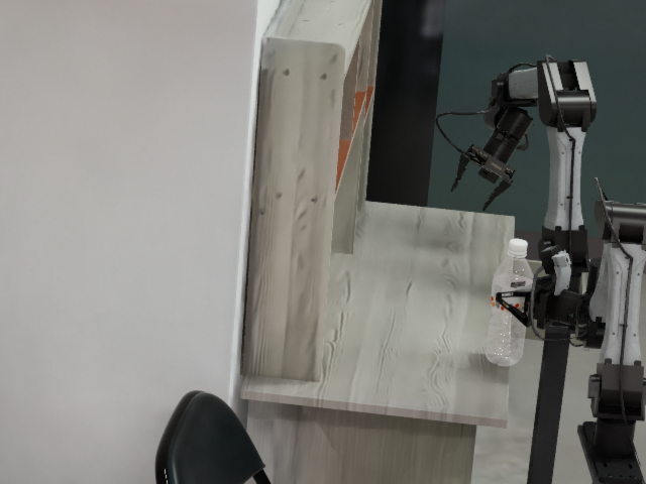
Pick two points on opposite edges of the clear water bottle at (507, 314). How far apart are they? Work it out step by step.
Actual span ≈ 20.5 cm
Edges: (500, 366), (516, 255)
Span in the image = √((516 − 500)² + (366 − 255)²) = 112 px
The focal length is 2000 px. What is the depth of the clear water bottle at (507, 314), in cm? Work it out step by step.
Depth = focal length × actual span / span in the image = 2000 × 20.5 / 112 = 366.1 cm
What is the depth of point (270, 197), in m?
3.325
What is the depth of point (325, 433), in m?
3.493
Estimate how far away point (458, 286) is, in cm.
389.7
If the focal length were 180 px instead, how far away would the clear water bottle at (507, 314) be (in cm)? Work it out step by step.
Depth = focal length × actual span / span in the image = 180 × 20.5 / 112 = 32.9 cm
